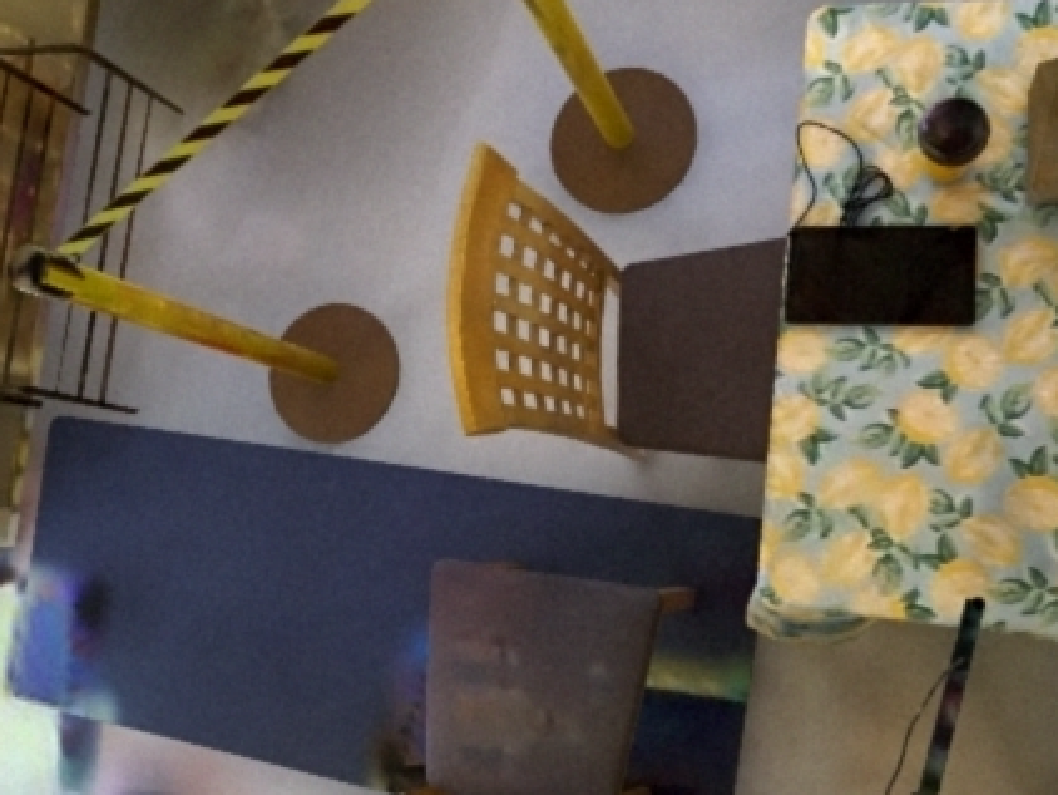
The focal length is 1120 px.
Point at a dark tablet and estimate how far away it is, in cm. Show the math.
Position in the image: (938, 259)
Opposite edges: (881, 225), (881, 325)
Apparent size = 325 - 225 = 100 px
Physical size: about 14.6 cm
Distance = focal length * physical size / apparent size = 1120 * 14.6 / 100 = 163.5 cm
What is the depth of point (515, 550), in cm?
249.8
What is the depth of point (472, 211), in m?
1.621
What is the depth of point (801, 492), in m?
1.610
